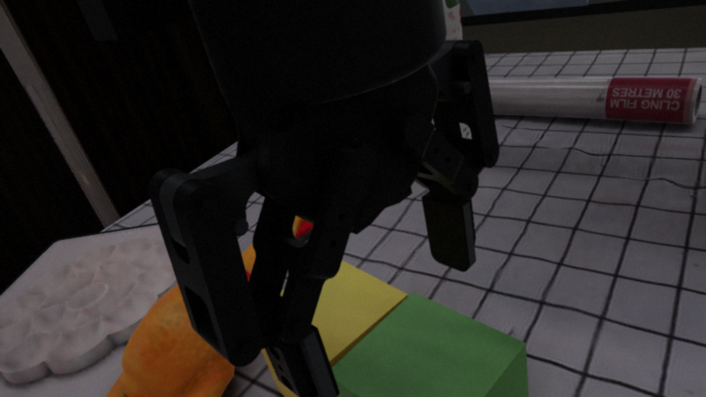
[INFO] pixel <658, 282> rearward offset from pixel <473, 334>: 0.10 metres
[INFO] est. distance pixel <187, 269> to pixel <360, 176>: 0.06 metres
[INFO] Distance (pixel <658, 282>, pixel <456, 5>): 0.31 metres
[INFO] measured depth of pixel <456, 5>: 0.49 metres
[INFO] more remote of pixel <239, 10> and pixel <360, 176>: Pixel <360, 176>
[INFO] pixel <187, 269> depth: 0.14 metres
